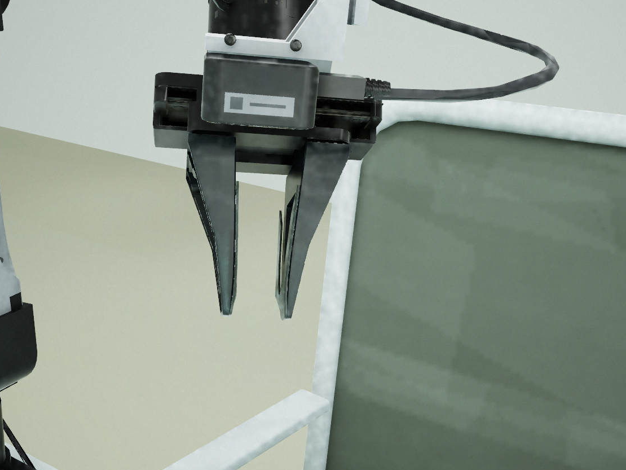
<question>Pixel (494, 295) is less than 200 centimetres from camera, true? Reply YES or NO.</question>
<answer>YES</answer>
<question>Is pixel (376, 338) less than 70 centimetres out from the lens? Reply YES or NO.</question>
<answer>NO</answer>
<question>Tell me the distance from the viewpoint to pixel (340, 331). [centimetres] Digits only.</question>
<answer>105.2</answer>
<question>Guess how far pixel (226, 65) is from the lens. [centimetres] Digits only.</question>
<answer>29.2</answer>
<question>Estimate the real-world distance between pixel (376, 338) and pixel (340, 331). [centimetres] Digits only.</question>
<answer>4.8</answer>
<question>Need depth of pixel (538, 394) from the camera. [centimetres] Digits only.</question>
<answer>96.8</answer>
